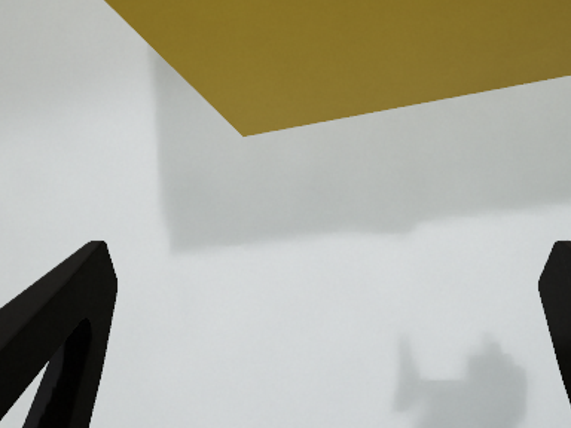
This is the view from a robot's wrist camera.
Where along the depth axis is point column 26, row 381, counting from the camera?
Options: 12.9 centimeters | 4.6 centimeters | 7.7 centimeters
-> 7.7 centimeters
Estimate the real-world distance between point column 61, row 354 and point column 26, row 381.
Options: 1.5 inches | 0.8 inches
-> 0.8 inches
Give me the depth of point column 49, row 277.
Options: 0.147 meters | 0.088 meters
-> 0.088 meters
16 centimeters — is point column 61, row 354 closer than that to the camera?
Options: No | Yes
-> Yes
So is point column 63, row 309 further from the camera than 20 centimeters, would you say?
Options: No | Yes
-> No
